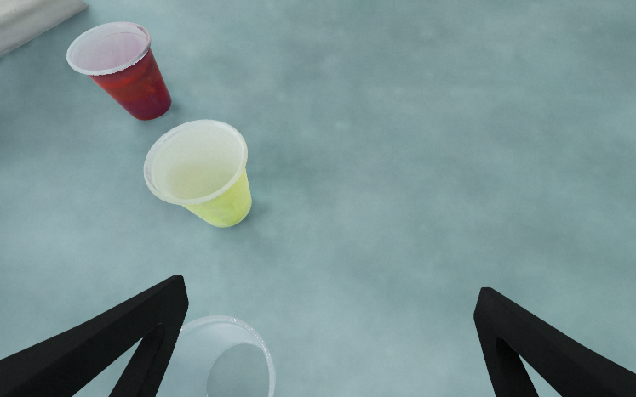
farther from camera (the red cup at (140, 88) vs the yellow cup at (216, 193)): red cup
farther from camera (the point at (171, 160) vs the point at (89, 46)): point at (89, 46)
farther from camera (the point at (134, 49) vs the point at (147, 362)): point at (134, 49)
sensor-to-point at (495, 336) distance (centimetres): 9.5
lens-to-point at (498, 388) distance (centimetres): 9.4
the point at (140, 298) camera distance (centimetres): 9.1
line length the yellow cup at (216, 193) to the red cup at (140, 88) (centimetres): 17.8
